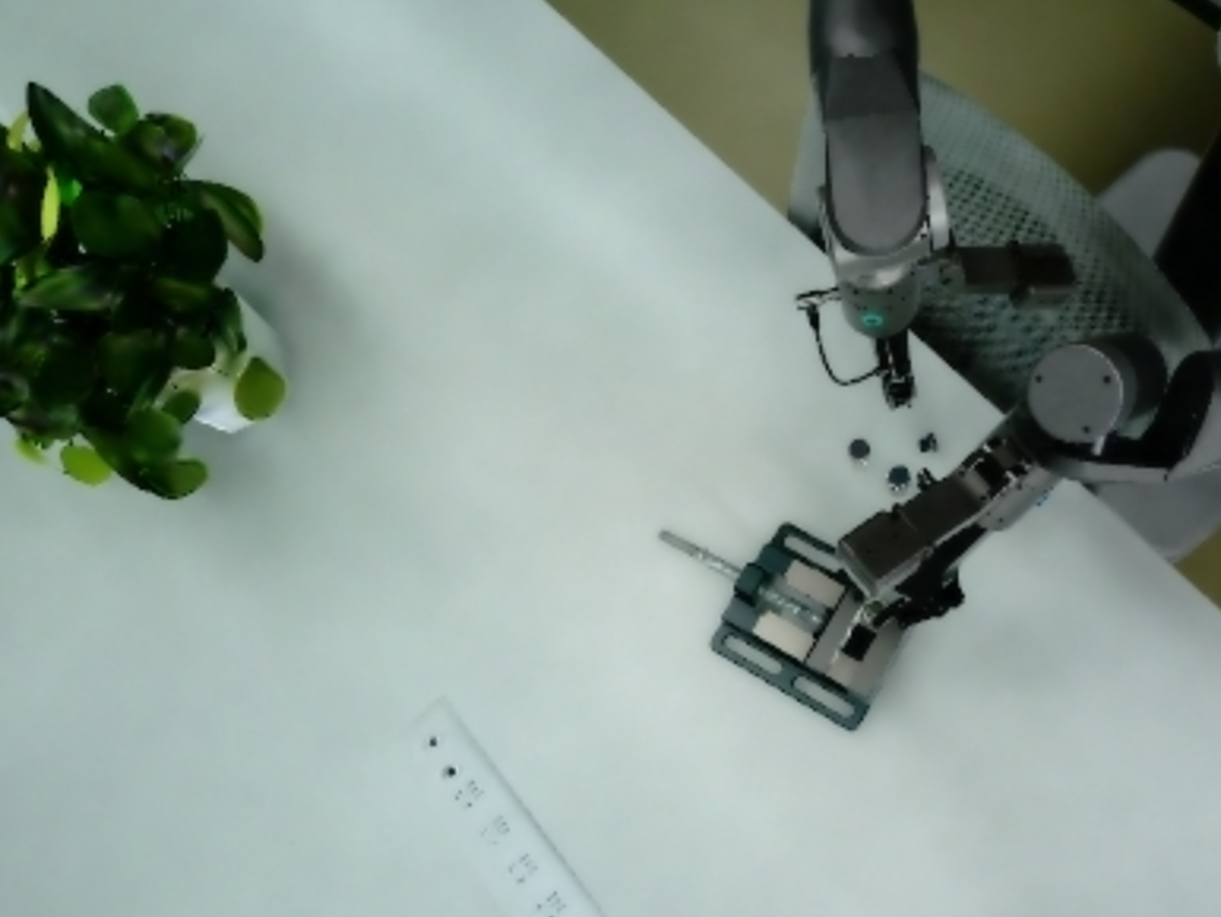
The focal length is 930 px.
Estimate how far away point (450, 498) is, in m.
0.928
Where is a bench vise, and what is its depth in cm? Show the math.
Position in the image: (808, 659)
Endpoints: (658, 531), (891, 669)
Apparent size = sqrt((891 - 658)^2 + (669 - 531)^2) = 271 px
Real size: about 25.0 cm
Distance from the camera = focal length * real size / apparent size = 930 * 25.0 / 271 = 85.8 cm
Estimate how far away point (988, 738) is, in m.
0.791
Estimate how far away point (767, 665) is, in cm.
83.7
